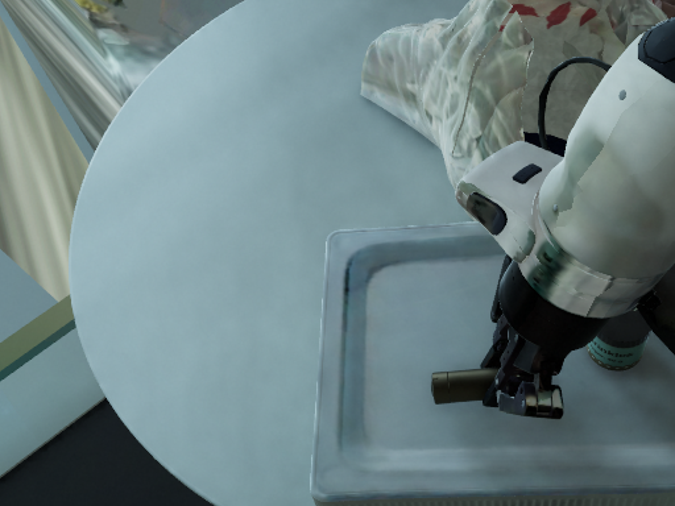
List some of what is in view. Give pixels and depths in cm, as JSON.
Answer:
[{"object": "bronze torch", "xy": [480, 378], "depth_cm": 63.2}]

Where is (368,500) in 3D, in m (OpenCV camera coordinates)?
(0.024, 0.192, 0.623)

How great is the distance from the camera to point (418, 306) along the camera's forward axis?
0.72 meters

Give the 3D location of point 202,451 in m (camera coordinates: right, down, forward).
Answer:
(-0.140, 0.206, 0.842)

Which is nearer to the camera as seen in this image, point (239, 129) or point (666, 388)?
point (666, 388)

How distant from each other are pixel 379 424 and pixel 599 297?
0.26m

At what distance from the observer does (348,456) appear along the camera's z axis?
2.111ft

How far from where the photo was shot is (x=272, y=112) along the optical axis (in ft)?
3.71

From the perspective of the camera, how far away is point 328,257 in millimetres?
760

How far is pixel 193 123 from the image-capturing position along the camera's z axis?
3.745 feet

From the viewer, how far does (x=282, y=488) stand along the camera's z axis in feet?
2.64

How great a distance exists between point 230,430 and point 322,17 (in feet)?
2.24

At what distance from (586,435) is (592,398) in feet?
0.11

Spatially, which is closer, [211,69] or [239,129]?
[239,129]

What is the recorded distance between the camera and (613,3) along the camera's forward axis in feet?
2.78

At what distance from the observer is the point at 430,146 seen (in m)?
1.04

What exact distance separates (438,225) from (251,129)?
1.449 ft
